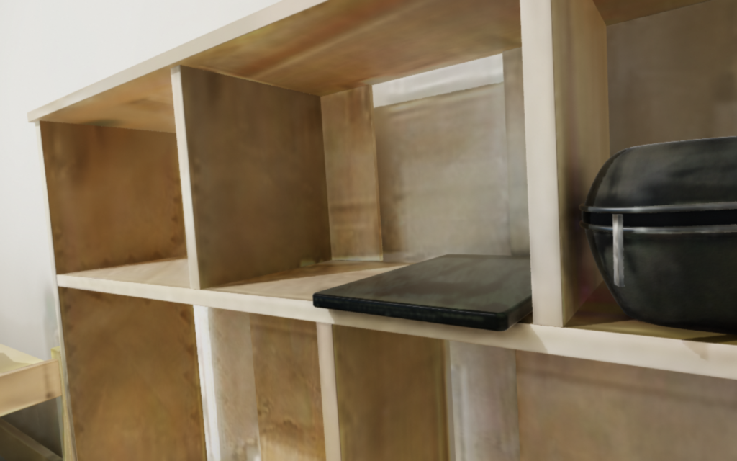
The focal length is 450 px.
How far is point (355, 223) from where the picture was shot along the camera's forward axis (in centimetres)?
68.1

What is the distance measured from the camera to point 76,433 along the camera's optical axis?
2.549ft

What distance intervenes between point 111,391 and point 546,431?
741mm

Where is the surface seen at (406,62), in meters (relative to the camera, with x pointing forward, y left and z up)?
(0.552, -0.046, 0.205)

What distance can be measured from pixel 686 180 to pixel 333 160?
1.655 feet

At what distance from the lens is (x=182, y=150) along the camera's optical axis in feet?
1.696

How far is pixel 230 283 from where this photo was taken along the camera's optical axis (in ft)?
1.817

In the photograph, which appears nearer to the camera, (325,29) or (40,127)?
(325,29)

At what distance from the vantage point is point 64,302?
76.5cm

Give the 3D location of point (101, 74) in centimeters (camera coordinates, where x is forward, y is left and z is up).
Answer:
(117.3, 69.5, 40.5)

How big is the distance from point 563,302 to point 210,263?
395 millimetres

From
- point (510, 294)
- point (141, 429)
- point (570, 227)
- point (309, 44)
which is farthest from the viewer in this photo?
point (141, 429)

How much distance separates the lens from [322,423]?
761 millimetres

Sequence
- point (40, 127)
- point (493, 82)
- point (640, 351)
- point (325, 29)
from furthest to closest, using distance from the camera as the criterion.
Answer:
point (40, 127)
point (493, 82)
point (325, 29)
point (640, 351)

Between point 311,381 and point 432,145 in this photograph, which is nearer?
point 432,145

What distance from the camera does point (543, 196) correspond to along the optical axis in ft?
0.960

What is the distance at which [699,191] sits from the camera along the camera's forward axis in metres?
0.249

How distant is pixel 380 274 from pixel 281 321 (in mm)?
383

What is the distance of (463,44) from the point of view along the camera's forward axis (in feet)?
1.638

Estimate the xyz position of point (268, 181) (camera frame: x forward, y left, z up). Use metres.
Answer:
(0.610, 0.135, 0.067)

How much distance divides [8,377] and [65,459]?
32.6 cm

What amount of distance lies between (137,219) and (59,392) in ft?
2.698

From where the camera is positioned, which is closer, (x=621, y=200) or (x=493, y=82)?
(x=621, y=200)
